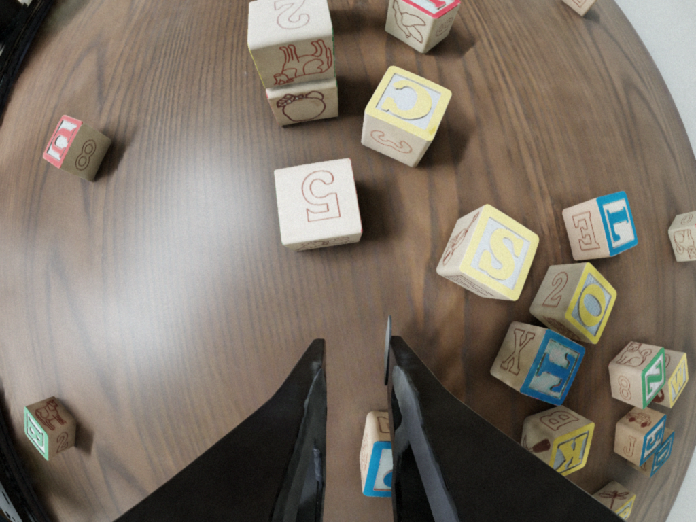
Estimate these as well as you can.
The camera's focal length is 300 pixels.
<question>Could you estimate how far the spot at (578, 180) is from the camera, in m? Just the number.</question>
<answer>0.141</answer>
<question>Tell me how far it is between the cube @ (569, 294) and the spot at (166, 162). In m, please. Just the number.</question>
<answer>0.213</answer>
<question>Please report the distance between the lens and the spot at (255, 311). In m, please. Just the number.</question>
<answer>0.135</answer>
<question>Let me know the depth of the spot at (612, 342). In m, please. Just the number.</question>
<answer>0.135</answer>
<question>The cube @ (569, 294) vs the spot at (166, 162): is the first one farther from the camera? True or false?</question>
<answer>False</answer>
